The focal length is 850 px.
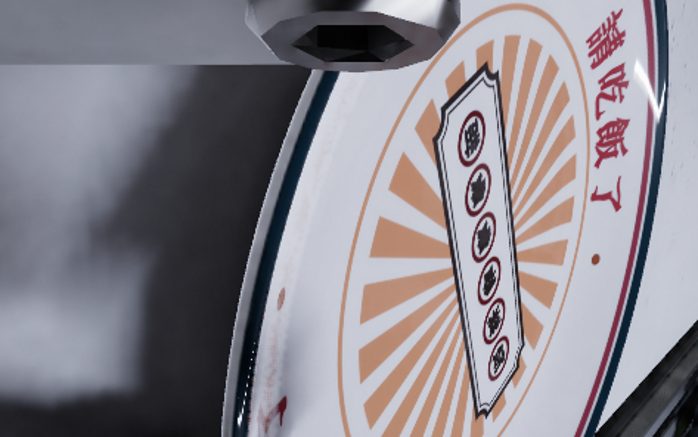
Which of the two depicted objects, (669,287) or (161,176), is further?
(669,287)

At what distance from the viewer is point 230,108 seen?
120 millimetres

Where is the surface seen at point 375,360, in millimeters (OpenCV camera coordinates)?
(5, 27, 158)

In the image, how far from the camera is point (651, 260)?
1.096 feet

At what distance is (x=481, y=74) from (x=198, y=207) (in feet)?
0.243

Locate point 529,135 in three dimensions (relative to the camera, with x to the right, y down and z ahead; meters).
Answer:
(0.042, -0.019, 0.195)

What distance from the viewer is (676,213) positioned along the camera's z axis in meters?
0.352

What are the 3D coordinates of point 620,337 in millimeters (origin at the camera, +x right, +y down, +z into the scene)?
(80, 35, 249)

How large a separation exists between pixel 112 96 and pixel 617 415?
375mm

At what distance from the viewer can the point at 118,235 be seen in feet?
0.356

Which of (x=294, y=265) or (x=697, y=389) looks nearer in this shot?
(x=294, y=265)

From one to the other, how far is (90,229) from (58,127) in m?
0.014

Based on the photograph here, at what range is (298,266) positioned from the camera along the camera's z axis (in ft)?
0.418

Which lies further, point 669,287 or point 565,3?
point 669,287

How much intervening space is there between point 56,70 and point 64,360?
0.116ft

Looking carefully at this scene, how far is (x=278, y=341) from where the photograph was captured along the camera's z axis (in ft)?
0.411

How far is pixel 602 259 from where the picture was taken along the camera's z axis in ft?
0.796

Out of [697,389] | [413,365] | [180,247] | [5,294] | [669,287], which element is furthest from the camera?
[697,389]

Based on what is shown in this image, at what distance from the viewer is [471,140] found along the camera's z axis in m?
0.171

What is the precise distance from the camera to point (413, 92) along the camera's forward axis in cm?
14.9

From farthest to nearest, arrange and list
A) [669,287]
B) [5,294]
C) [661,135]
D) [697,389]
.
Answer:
[697,389] → [669,287] → [661,135] → [5,294]

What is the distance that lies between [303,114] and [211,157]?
21 millimetres
